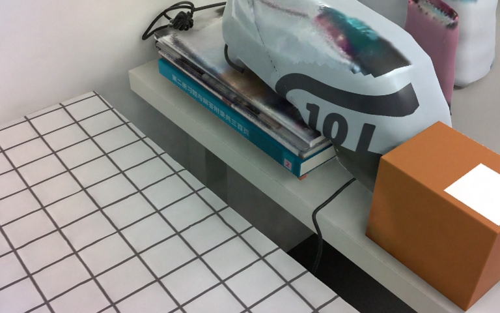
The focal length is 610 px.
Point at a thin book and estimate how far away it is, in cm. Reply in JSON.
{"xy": [305, 154], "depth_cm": 63.5}
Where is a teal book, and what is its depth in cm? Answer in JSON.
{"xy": [262, 139], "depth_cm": 66.8}
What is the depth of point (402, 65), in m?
0.605
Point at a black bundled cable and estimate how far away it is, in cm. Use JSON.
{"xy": [177, 23], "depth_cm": 79.0}
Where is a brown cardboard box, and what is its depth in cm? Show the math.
Pixel: (428, 229)
Edge pixels: (404, 265), (492, 150)
Size in pixels = √((492 − 404)² + (265 − 150)²) = 145 px
Physical size ≈ 13.6 cm
Distance = focal length × physical size ÷ size in pixels = 610 × 13.6 ÷ 145 = 57.2 cm
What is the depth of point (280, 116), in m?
0.662
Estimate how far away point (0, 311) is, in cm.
55.0
